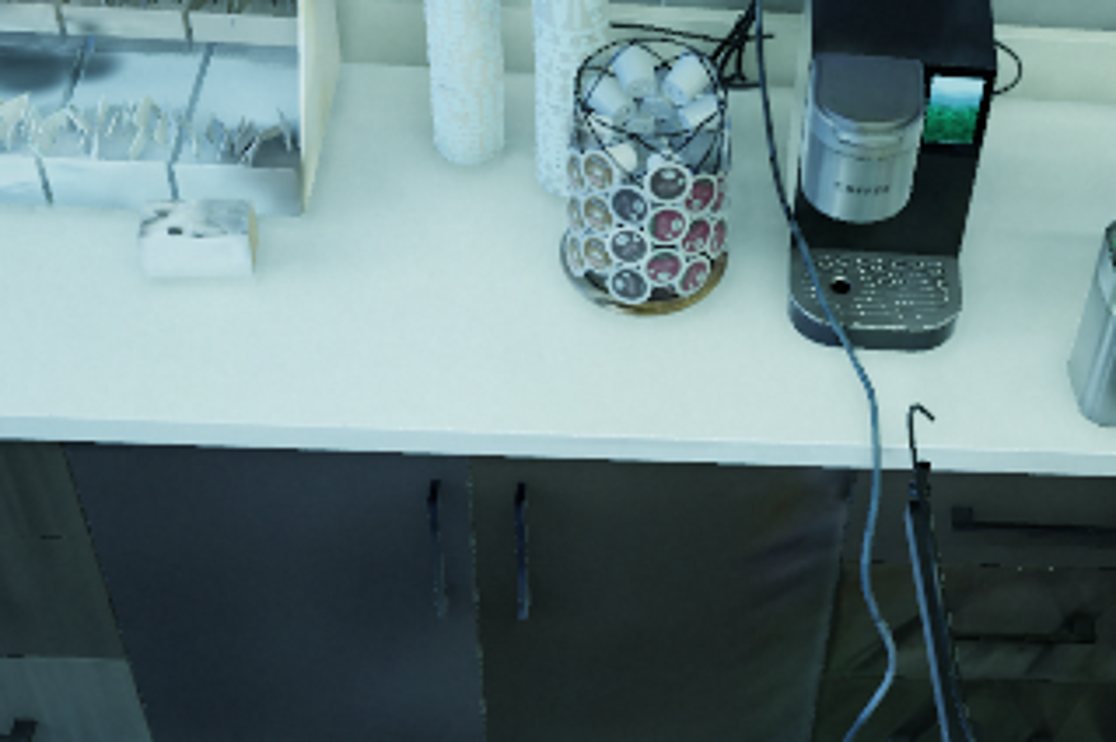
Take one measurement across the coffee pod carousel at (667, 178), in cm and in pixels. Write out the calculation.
True span ≈ 17.6 cm
Edges: (567, 175), (727, 180)
Apparent span = √((727 − 567)² + (180 − 175)²) = 160 px
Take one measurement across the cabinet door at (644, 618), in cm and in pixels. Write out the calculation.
True span ≈ 42.2 cm
Edges: (479, 615), (828, 622)
Apparent span = √((828 − 479)² + (622 − 615)²) = 349 px
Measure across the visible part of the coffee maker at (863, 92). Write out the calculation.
True span ≈ 22.9 cm
Edges: (794, 86), (989, 105)
Apparent span = √((989 − 794)² + (105 − 86)²) = 196 px
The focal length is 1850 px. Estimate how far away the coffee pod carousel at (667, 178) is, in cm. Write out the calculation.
Depth = focal length × true span / apparent span = 1850 × 17.6 / 160 = 203.5 cm
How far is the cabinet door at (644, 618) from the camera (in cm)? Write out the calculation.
Depth = focal length × true span / apparent span = 1850 × 42.2 / 349 = 223.7 cm
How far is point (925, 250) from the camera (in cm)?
216.4
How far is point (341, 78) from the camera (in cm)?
234.6
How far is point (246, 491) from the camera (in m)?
2.046
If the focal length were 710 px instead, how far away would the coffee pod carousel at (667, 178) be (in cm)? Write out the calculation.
Depth = focal length × true span / apparent span = 710 × 17.6 / 160 = 78.1 cm
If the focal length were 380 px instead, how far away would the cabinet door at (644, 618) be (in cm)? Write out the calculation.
Depth = focal length × true span / apparent span = 380 × 42.2 / 349 = 45.9 cm
